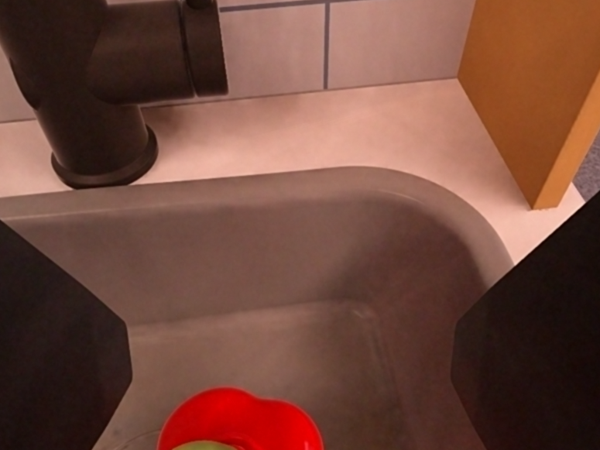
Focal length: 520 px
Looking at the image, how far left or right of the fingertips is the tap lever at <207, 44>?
1.0 inches left

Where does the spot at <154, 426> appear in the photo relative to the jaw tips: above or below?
Below

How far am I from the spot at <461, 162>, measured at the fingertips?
About 4.7 inches

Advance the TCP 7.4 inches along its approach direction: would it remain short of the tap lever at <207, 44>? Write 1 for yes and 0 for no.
0

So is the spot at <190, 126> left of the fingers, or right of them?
Left

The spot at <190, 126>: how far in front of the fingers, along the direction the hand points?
About 4.8 inches

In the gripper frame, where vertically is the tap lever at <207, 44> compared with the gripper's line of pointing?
2.1 inches up

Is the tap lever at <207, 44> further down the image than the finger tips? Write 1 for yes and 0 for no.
0

